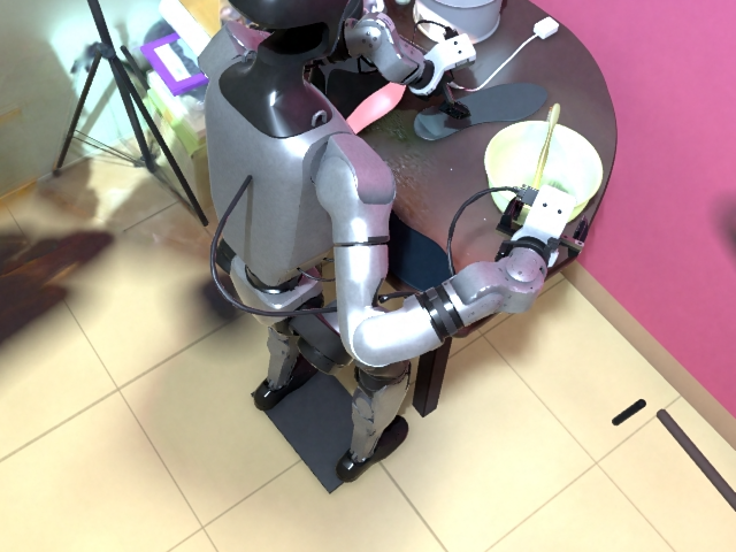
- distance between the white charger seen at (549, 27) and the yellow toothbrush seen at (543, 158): 0.36m.
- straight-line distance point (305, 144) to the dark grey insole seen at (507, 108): 0.62m.
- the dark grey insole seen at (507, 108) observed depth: 1.46m.
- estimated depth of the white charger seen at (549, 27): 1.54m.
